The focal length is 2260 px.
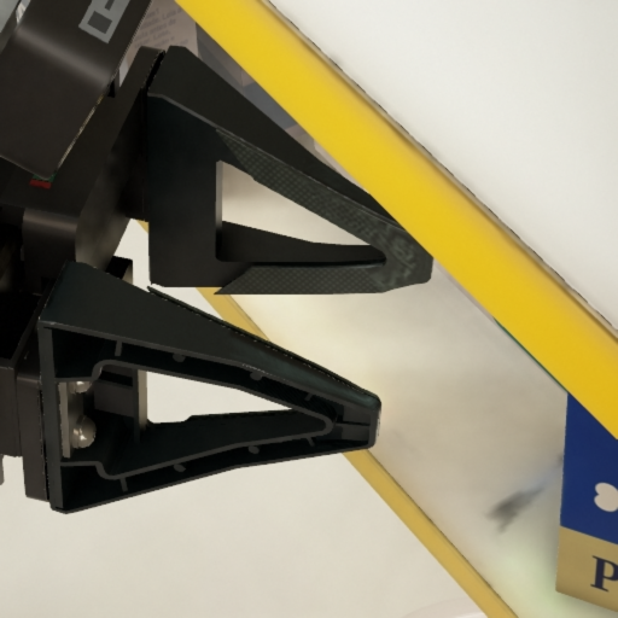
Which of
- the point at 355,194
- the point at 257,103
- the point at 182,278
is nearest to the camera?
the point at 355,194

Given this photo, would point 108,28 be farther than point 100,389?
No

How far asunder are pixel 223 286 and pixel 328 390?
0.267ft

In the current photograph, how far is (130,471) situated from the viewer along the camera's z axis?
537 millimetres

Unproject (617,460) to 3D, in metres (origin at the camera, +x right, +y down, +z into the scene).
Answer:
(0.075, 0.037, 0.549)

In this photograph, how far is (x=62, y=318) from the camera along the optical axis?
0.500m

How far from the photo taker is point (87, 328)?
0.501m

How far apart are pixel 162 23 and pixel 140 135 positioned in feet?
0.347

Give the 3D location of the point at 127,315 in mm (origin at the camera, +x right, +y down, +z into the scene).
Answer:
(-41, 2, 508)

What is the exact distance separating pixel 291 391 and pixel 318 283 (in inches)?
2.38

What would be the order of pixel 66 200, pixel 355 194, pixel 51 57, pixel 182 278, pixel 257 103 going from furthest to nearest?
pixel 257 103
pixel 182 278
pixel 355 194
pixel 66 200
pixel 51 57

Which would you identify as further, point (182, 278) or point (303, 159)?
point (182, 278)

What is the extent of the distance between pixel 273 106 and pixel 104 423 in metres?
0.193

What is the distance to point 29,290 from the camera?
0.539 metres

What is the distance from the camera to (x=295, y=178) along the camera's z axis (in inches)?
21.93

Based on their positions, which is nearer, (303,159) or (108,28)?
(108,28)

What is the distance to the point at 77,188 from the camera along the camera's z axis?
52.8 centimetres

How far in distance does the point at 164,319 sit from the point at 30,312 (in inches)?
2.40

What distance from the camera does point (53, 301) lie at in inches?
19.82

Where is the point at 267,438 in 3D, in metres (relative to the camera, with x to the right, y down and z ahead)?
(-0.010, 0.031, 0.531)

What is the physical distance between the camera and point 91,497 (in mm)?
546

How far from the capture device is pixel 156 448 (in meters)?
0.540

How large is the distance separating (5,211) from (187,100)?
58mm
